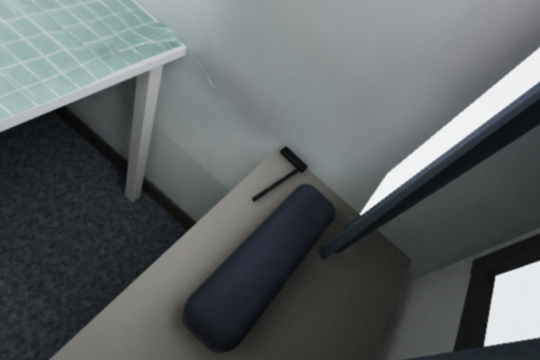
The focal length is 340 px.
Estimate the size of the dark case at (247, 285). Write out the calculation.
Physical size ≈ 34.4 cm
Opposite edges: (197, 339), (328, 199)
Size in the image = √((328 - 197)² + (339 - 199)²) = 192 px
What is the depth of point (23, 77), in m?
0.580
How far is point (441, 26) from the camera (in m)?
0.519
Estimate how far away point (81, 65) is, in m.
0.640
